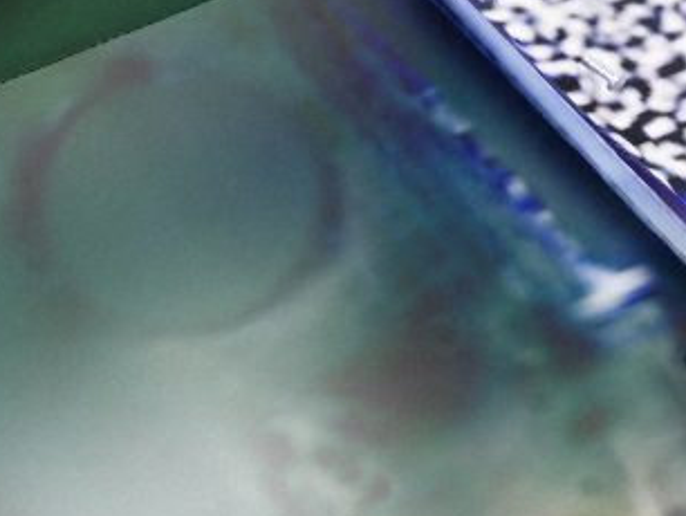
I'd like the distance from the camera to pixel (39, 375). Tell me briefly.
That's 7.9 in.

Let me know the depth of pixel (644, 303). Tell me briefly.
7.7 in.

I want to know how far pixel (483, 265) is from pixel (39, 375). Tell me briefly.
I'd say 4.3 in.

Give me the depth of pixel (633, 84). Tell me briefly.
About 8.0 in.

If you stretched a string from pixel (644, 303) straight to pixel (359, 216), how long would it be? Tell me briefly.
Estimated: 2.7 in.

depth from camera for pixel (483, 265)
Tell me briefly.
Roughly 7.9 in from the viewpoint.

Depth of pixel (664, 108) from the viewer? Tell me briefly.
Maybe 7.8 in.

